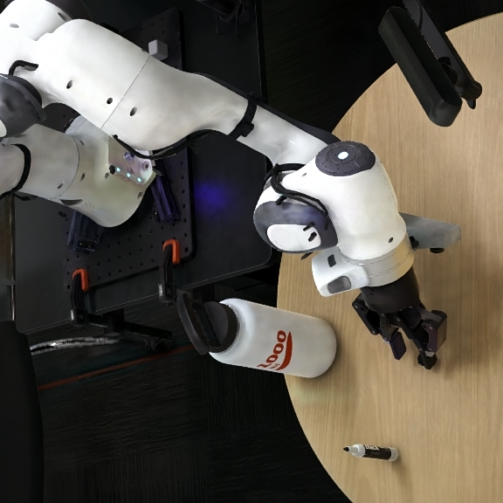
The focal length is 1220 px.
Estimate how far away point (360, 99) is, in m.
1.846
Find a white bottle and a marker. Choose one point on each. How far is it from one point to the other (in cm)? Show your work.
White bottle: at (268, 344), depth ≈ 166.6 cm
Marker: at (354, 450), depth ≈ 161.7 cm
Offset across the image ≈ 17.8 cm
Depth offset = 166.6 - 161.7 = 4.9 cm
Total distance = √(offset across the image² + depth offset²) = √(17.8² + 4.9²) = 18.5 cm
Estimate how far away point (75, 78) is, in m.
1.441
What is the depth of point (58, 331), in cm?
321.1
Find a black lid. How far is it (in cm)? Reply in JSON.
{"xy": [220, 320], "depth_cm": 162.7}
